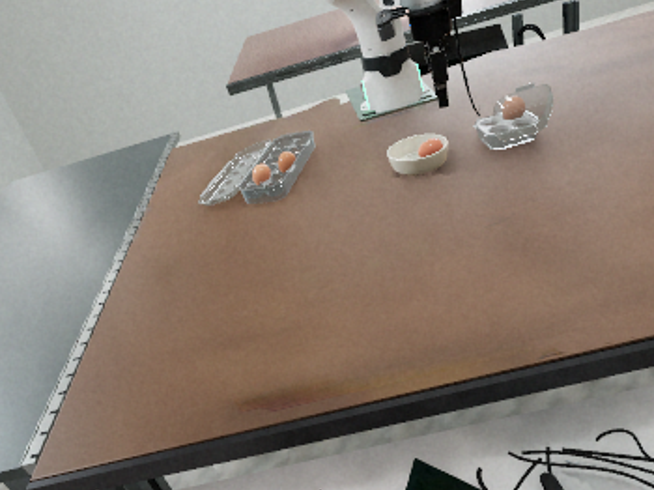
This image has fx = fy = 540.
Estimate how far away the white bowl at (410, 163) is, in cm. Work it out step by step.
Physical size: about 11.0 cm
Edges: (388, 159), (446, 150)
Size in the image = sqrt((446 - 388)^2 + (159 - 150)^2) = 59 px
Depth = focal length * physical size / size in the image = 540 * 11.0 / 59 = 100.7 cm
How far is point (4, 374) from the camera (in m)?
0.877
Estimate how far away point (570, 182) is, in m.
0.878
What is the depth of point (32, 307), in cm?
104.8
